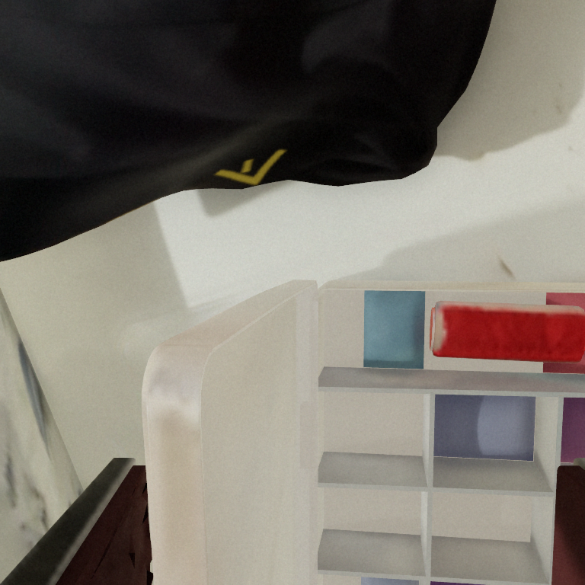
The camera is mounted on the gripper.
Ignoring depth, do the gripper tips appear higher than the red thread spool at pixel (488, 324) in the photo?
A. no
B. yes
A
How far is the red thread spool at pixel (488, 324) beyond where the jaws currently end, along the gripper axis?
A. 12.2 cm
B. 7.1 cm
A
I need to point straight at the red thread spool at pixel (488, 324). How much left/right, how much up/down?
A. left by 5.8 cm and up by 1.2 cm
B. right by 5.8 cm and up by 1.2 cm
B
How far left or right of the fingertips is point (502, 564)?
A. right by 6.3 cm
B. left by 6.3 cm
A
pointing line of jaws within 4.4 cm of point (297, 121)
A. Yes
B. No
B
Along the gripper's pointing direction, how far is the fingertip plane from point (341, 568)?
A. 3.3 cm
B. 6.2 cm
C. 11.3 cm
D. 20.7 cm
C
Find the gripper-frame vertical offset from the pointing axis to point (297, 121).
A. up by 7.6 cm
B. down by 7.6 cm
A
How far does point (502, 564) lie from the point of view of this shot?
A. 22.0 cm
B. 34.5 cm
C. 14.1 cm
A
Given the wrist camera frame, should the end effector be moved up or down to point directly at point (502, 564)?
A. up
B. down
B
